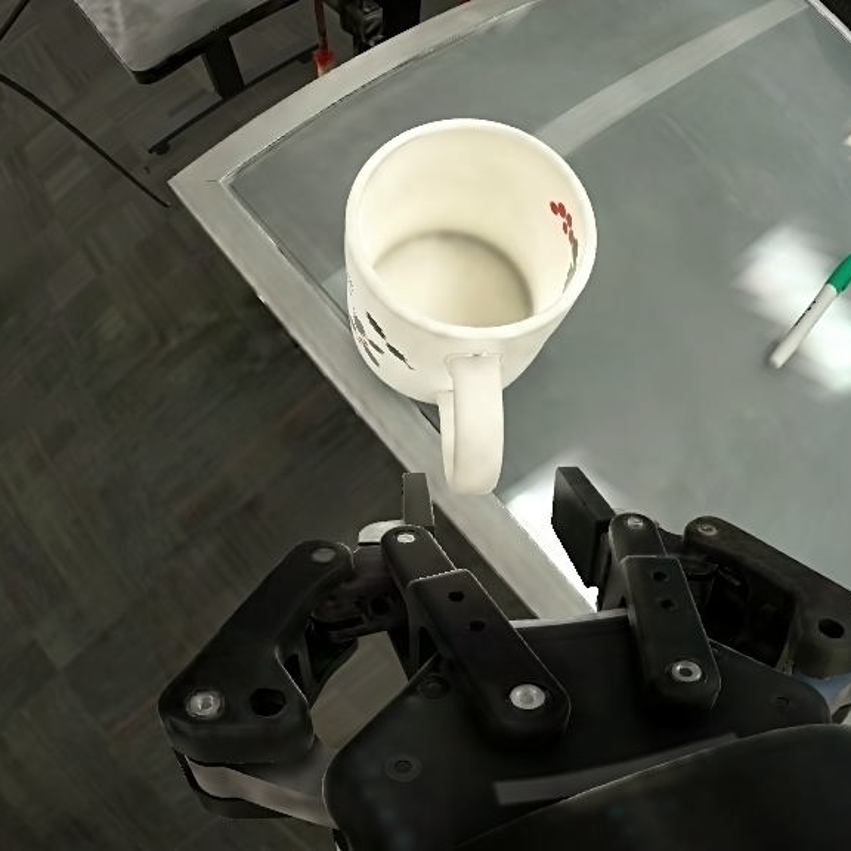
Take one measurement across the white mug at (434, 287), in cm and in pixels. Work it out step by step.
Real size ≈ 7.6 cm
Opposite edges: (344, 247), (546, 338)
Apparent size = √((546 − 344)² + (338 − 247)²) = 222 px
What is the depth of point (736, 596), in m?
0.12
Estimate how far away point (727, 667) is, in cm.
7.8
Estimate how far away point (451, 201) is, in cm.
24.4
